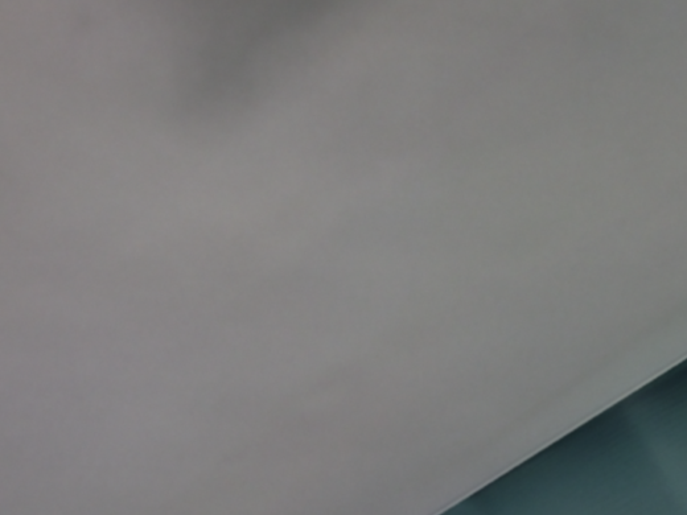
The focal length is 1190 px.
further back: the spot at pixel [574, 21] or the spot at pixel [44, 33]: The spot at pixel [574, 21]
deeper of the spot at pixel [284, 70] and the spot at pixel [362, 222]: The spot at pixel [362, 222]
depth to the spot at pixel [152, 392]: 36 centimeters
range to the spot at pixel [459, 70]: 30 centimeters
